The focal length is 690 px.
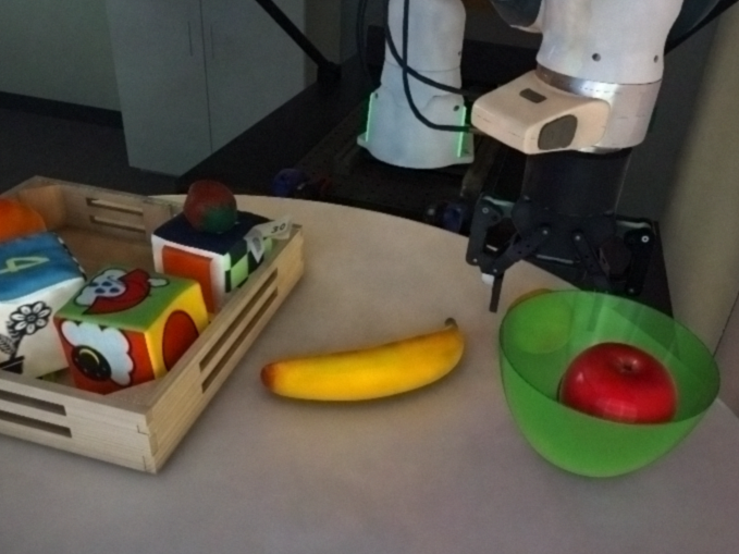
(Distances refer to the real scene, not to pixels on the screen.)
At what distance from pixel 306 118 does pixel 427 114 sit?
37.2 centimetres

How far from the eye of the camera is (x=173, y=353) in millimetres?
506

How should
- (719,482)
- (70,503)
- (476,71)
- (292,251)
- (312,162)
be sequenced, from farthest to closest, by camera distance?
(476,71), (312,162), (292,251), (719,482), (70,503)

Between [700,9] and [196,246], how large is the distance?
43.8cm

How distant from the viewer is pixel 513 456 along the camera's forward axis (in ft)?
1.661

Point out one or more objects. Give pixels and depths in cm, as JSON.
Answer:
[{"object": "yellow banana", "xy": [355, 371], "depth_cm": 52.8}, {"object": "strawberry", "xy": [214, 210], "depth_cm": 57.6}, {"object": "green bowl", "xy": [562, 315], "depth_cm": 55.0}]

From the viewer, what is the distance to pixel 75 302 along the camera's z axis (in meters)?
0.498

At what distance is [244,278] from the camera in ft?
1.998

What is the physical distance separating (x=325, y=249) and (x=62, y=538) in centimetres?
39.9

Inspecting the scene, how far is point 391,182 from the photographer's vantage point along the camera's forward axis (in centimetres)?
104.5

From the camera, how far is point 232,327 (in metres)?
0.566

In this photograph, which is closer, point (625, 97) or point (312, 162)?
point (625, 97)

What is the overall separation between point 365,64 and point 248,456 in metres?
0.792

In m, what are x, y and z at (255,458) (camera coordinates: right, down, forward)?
(-0.082, 0.130, 0.494)

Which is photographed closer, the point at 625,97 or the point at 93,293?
the point at 625,97

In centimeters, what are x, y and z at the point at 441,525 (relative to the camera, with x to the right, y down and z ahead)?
(4.7, 16.4, 45.2)

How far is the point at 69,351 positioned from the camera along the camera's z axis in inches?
19.76

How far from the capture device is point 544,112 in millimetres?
453
